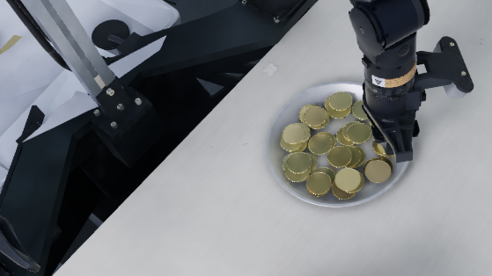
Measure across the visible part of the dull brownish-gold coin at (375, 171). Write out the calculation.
Physical size: about 3.4 cm
Endpoints: (365, 171), (391, 171)
Size in the image = 391 - 365 = 26 px
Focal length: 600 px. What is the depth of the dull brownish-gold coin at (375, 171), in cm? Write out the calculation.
Depth = focal length * physical size / size in the image = 600 * 3.4 / 26 = 78.5 cm
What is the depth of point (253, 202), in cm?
80.7
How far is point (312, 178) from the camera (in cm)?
79.8
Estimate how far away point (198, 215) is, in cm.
81.0
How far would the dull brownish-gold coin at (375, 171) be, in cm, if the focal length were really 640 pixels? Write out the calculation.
Depth = focal length * physical size / size in the image = 640 * 3.4 / 26 = 83.7 cm
